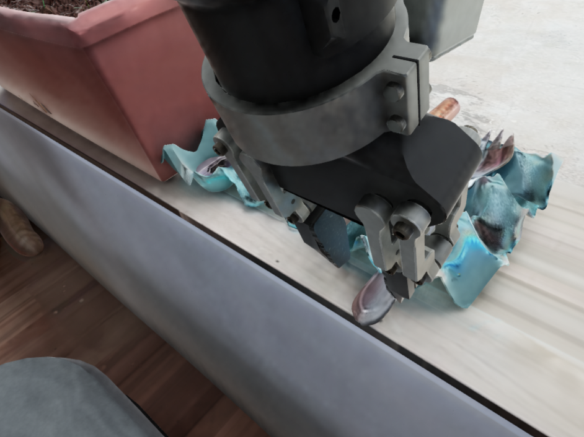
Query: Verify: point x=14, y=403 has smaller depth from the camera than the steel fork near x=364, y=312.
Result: no
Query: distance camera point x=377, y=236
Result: 130mm
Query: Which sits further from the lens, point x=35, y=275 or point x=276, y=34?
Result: point x=35, y=275
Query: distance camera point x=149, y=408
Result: 752mm
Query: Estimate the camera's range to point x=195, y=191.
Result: 385mm
